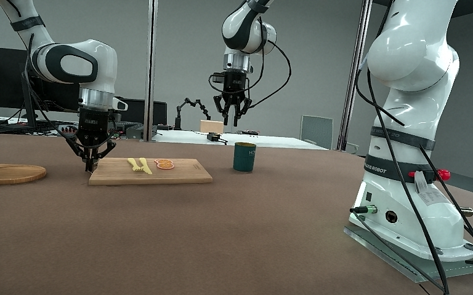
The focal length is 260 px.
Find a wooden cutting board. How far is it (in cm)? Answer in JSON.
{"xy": [191, 168], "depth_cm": 86.1}
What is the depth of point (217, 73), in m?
0.93
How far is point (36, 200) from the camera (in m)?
0.56
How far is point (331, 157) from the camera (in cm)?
142.6
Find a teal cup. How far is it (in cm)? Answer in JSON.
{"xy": [244, 160], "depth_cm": 93.5}
